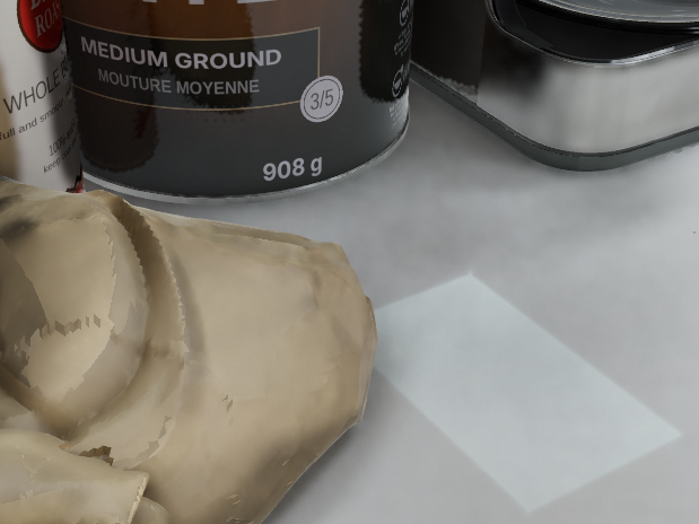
Q: How far off is the point at (262, 142) from whoever took this picture?
(A) 20.0 cm (B) 42.7 cm
A: B
Q: How far off is the point at (80, 83) from whoever took this picture?
(A) 93.9 cm (B) 42.8 cm (C) 206.3 cm
A: B
Q: How far off is the point at (174, 400) from whoever took this picture?
(A) 16.4 cm (B) 10.2 cm (C) 26.5 cm
A: C
